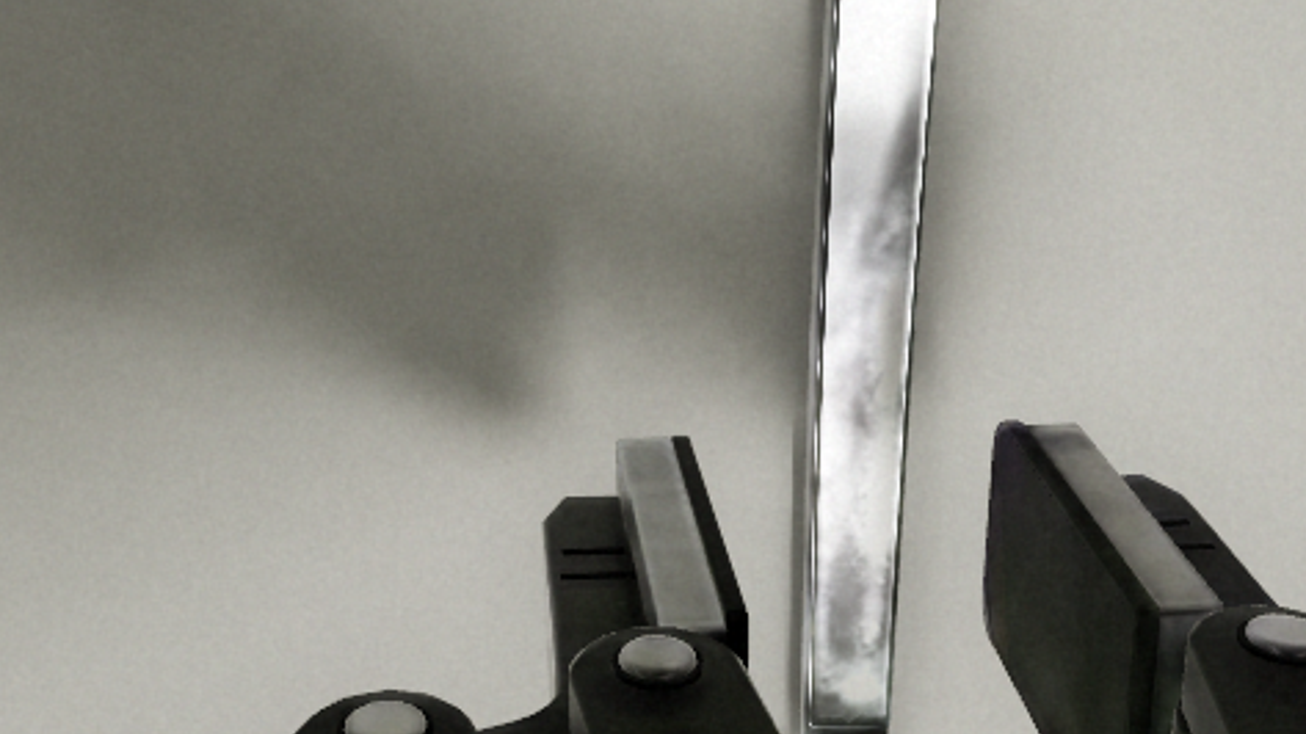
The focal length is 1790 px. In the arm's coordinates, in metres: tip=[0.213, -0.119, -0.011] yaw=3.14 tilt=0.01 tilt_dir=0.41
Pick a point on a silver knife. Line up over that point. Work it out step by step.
Silver knife: pixel (843, 663)
Where the gripper would land: (785, 406)
Offset right in the image ≈ 0.007 m
Offset up in the image ≈ -0.030 m
Image right, in the arm's axes = (cos(yaw), sin(yaw)) = (cos(3.14), sin(3.14)) = (-1.000, 0.002)
Image up, in the arm's axes = (-sin(yaw), cos(yaw)) = (-0.002, -1.000)
Move = offset right * image right + offset up * image up = 0.007 * (-1.000, 0.002) + (-0.030) * (-0.002, -1.000) = (-0.007, 0.030) m
New position = tip + move = (0.213, -0.119) + (-0.007, 0.030) = (0.206, -0.089) m
Distance to move = sqrt((-0.007)^2 + 0.030^2) = 0.031 m
Already lined up (within 0.02 m)? 0.031 >= 0.02, so no
